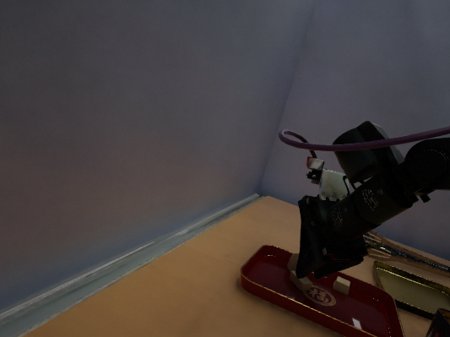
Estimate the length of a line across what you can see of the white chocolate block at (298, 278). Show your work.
Actual size: about 4.0 cm
Opposite edges: (291, 271), (309, 289)
Size in the image = sqrt((309 - 291)^2 + (289 - 271)^2) = 25 px
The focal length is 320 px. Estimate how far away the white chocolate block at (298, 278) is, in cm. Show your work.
Distance = focal length * actual size / size in the image = 320 * 4.0 / 25 = 51.2 cm
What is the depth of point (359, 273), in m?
0.653
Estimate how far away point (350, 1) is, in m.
1.047
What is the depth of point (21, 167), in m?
0.276
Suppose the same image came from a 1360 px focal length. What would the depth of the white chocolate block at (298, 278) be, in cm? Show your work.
Distance = focal length * actual size / size in the image = 1360 * 4.0 / 25 = 217.6 cm
